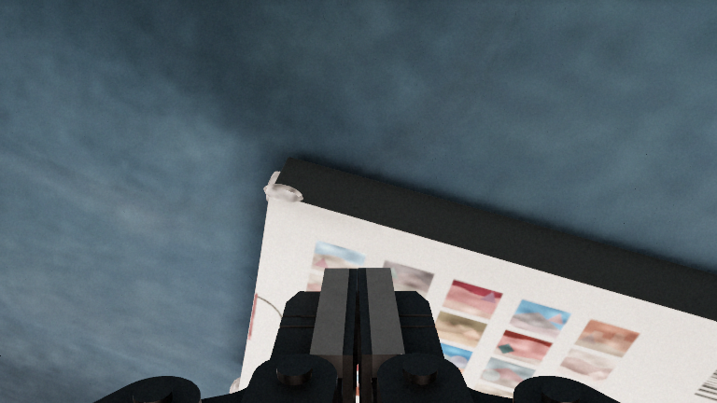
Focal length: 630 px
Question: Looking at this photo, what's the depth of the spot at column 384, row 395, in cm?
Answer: 8.4 cm.

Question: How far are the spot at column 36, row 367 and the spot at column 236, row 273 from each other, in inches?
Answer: ~4.4 in

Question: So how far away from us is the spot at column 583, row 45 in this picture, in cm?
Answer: 14.4 cm or so.

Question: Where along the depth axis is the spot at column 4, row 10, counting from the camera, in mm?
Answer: About 162 mm from the camera.

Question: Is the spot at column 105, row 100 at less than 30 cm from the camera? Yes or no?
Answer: Yes.

